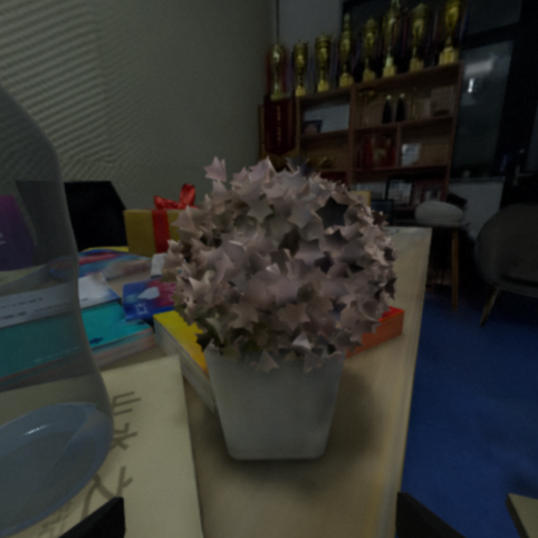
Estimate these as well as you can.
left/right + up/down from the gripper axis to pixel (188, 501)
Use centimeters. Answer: 3.4 centimeters to the left and 3.1 centimeters down
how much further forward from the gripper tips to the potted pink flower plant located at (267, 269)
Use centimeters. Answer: About 2.3 centimeters
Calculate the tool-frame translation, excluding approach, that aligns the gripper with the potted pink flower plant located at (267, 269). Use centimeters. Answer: 0.3 centimeters to the right and 7.8 centimeters up
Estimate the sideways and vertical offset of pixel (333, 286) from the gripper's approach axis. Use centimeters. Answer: 2.9 centimeters to the right and 7.0 centimeters up
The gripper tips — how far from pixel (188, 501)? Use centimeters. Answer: About 5.8 centimeters
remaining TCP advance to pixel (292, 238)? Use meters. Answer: About 0.034 meters
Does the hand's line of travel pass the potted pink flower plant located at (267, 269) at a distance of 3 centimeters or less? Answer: No
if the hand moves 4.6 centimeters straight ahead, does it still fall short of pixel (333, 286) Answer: No
